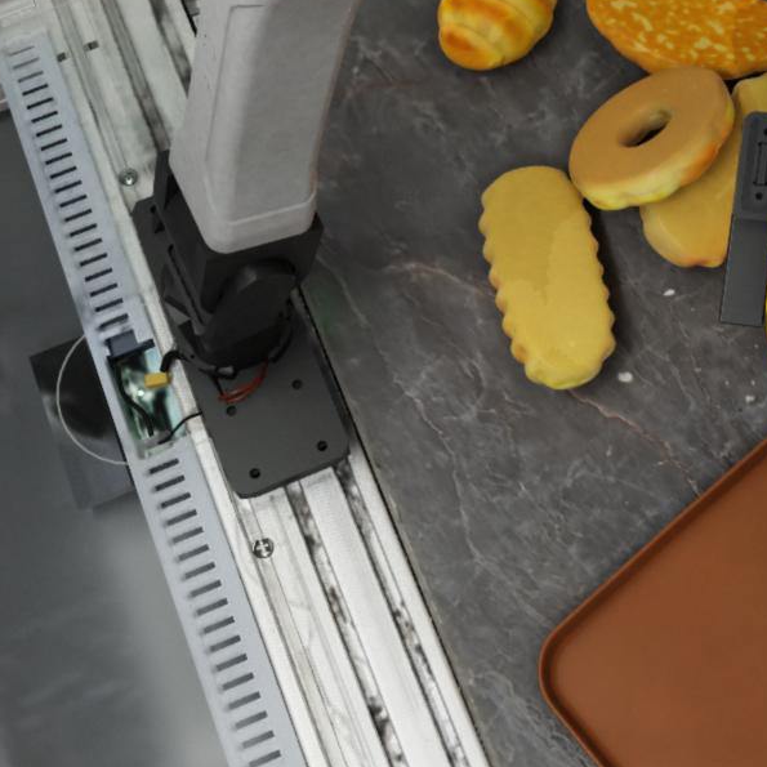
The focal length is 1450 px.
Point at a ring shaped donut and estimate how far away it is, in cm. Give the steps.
Position in the image: (621, 126)
Opposite edges: (576, 187), (728, 90)
Size in pixels = √((728 - 576)² + (187 - 90)²) = 180 px
Actual size ≈ 10.2 cm
Depth = focal length × actual size / size in pixels = 1450 × 10.2 / 180 = 82.2 cm
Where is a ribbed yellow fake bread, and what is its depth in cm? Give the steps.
Position in the image: (536, 263)
Opposite edges: (497, 289), (601, 264)
Size in pixels = √((601 - 497)² + (289 - 264)²) = 107 px
Actual size ≈ 6.2 cm
Depth = focal length × actual size / size in pixels = 1450 × 6.2 / 107 = 84.0 cm
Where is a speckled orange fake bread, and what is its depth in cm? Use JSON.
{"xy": [647, 27], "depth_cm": 87.8}
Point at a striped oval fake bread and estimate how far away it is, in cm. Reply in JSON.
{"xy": [489, 19], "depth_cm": 88.8}
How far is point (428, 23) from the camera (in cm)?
93.1
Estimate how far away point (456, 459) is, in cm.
82.0
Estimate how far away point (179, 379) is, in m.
0.851
